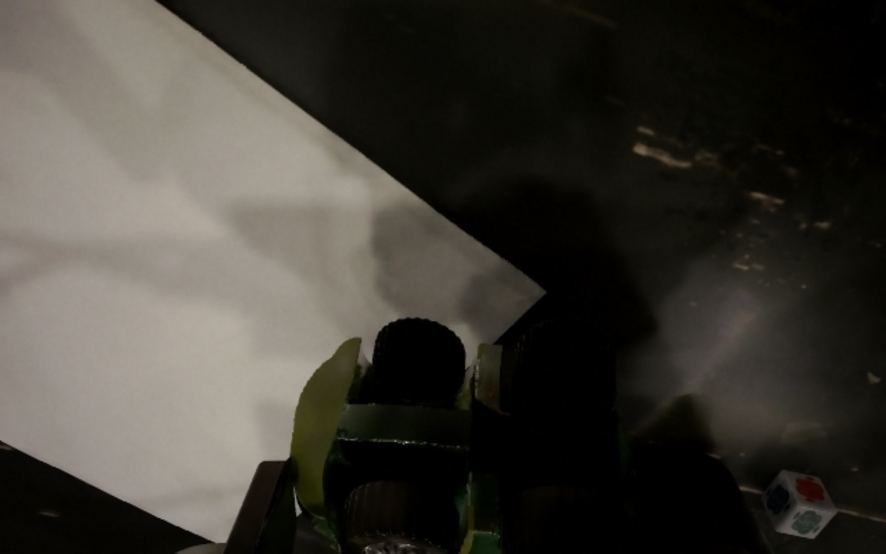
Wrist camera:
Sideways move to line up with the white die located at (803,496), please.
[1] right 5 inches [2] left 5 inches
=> [1]
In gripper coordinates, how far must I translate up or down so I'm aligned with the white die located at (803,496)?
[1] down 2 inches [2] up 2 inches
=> [1]
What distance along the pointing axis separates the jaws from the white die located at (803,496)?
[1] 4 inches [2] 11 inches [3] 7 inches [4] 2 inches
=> [4]
